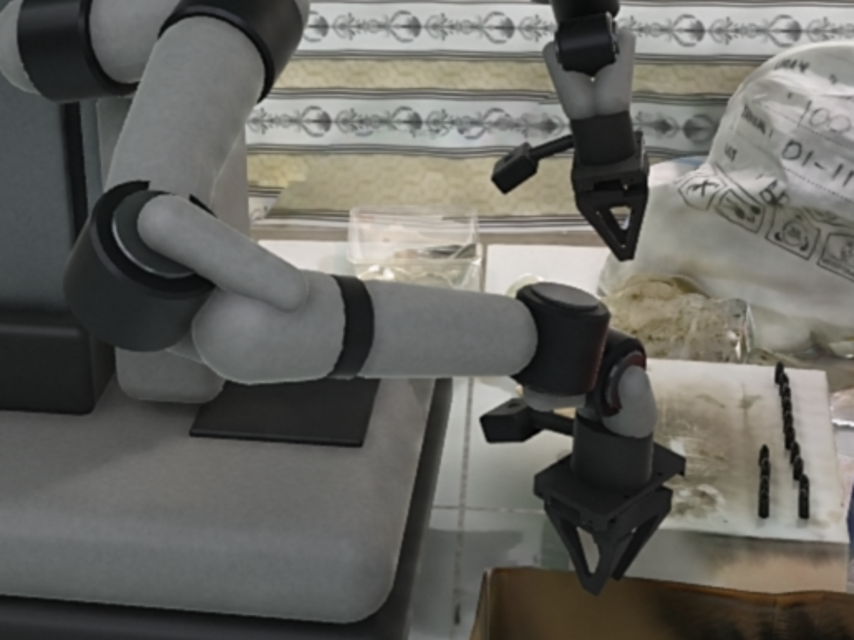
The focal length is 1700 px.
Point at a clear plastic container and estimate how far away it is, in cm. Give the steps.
Position in the image: (385, 234)
Edges: (348, 234), (479, 234)
Span in the image = 479 - 348 = 131 px
Real span ≈ 16.3 cm
Depth = focal length * real span / span in the image = 1700 * 16.3 / 131 = 211.5 cm
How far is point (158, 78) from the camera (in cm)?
111.0
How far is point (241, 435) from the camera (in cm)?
143.6
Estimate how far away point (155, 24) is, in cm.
121.8
